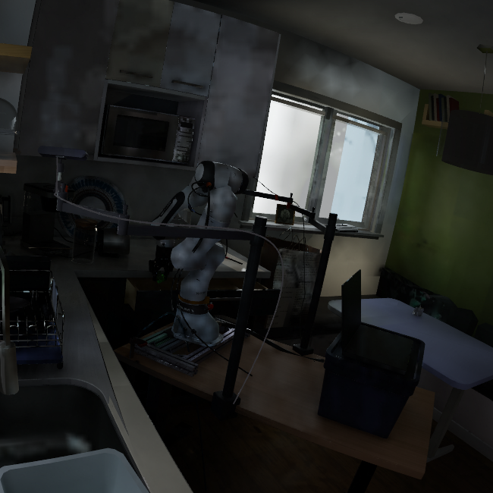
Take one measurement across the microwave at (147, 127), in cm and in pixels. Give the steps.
Real size: about 25.8 cm
Edge pixels: (143, 158), (150, 110)
Apparent size = sqrt((150 - 143)^2 + (158 - 110)^2) = 49 px
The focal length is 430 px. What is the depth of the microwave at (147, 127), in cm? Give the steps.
Depth = focal length * real size / apparent size = 430 * 25.8 / 49 = 226.4 cm
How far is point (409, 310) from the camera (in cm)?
276.7
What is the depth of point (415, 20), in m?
1.923
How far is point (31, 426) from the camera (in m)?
1.092
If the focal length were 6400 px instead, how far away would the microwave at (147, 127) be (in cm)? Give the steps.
Depth = focal length * real size / apparent size = 6400 * 25.8 / 49 = 3369.8 cm
